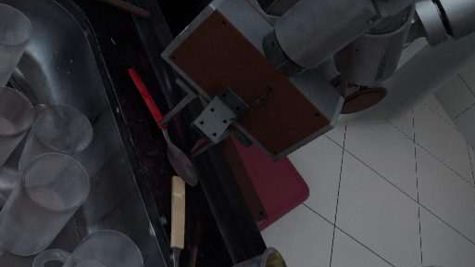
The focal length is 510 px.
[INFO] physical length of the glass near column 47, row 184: 0.128 m
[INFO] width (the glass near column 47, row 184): 0.069 m
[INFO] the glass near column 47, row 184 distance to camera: 0.601 m
